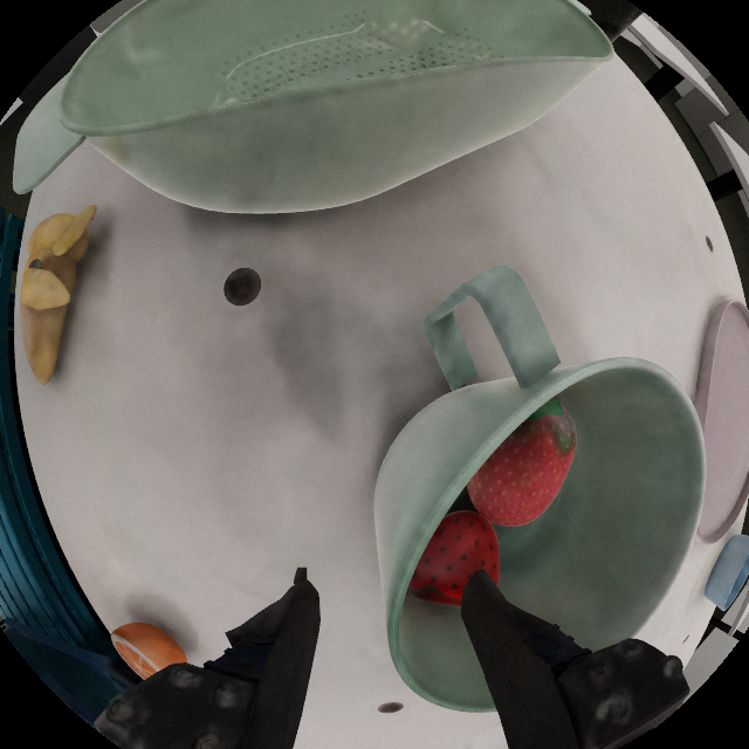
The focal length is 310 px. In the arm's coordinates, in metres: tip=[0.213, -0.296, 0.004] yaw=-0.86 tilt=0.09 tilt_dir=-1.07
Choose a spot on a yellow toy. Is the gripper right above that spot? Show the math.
Yellow toy: at (42, 349)
Where the gripper would land: (389, 580)
Error right in the image ~ -0.190 m
Error up in the image ~ 0.079 m
Image right, in the arm's axes = (cos(yaw), sin(yaw)) = (cos(-0.86), sin(-0.86)) = (0.652, -0.758)
Image up, in the arm's axes = (-sin(yaw), cos(yaw)) = (0.758, 0.652)
Move = error right * image right + error up * image up = -0.190 * (0.652, -0.758) + 0.079 * (0.758, 0.652) = (-0.064, 0.196) m
New position = tip + move = (0.213, -0.296) + (-0.064, 0.196) = (0.149, -0.100) m
Length of the move = sqrt((-0.064)**2 + 0.196**2) = 0.206 m
Lined up (within 0.02 m)? 0.206 >= 0.02, so no
